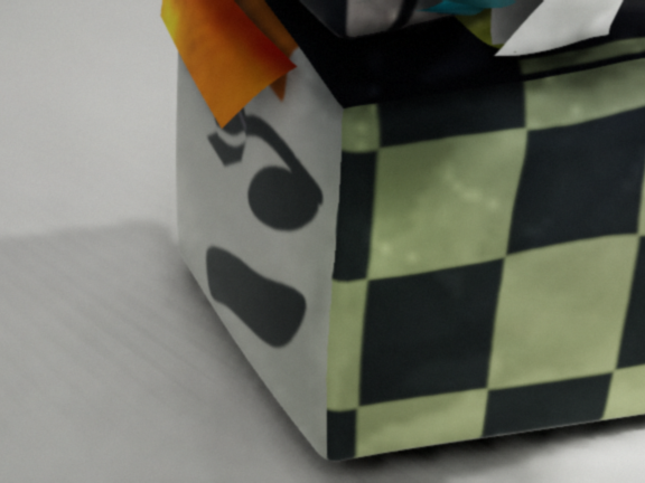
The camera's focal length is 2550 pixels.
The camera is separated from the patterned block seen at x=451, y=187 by 412 mm.
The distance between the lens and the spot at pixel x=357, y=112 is 399 mm.
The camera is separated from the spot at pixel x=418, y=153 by 407 mm.
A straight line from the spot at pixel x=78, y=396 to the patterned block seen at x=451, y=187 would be 85 mm long.
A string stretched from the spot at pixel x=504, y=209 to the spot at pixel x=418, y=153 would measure 21 mm.
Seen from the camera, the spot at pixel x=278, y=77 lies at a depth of 408 mm.
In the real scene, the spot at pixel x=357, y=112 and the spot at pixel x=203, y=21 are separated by 44 mm, point to point.
